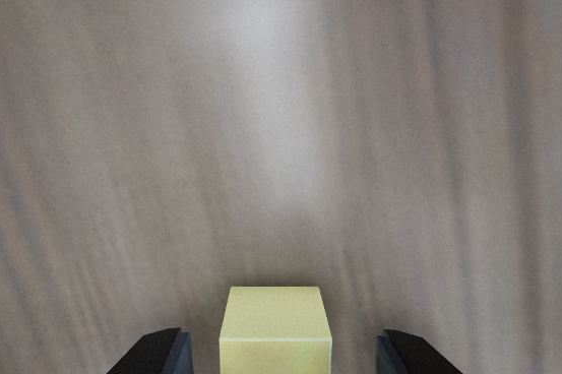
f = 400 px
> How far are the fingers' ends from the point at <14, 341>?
3.7 in
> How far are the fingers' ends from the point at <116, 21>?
4.2 in
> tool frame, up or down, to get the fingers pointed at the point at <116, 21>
up
